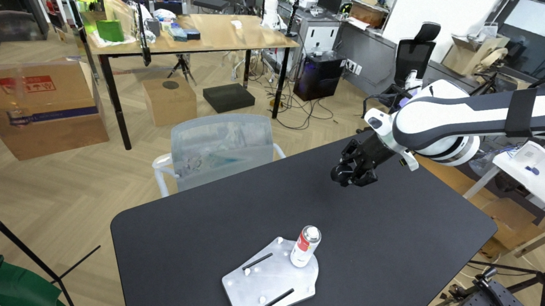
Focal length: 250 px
| Distance (the spot at [528, 95], the black can lid @ [344, 170]) (m) | 0.408 |
| depth of the spot at [260, 261] (m) | 0.737 |
| far object the spot at [269, 184] vs the black can lid @ [344, 170] | spot at [269, 184] |
| 3D distance between the spot at [304, 233] and the spot at [260, 261] (m) | 0.188 |
| the spot at [466, 200] depth value (m) | 1.090 |
| less depth (the spot at [304, 233] vs the spot at [226, 183]) | spot at [304, 233] |
| the spot at [528, 95] depth (m) | 0.338 |
| the spot at [231, 256] camera depth (m) | 0.732 |
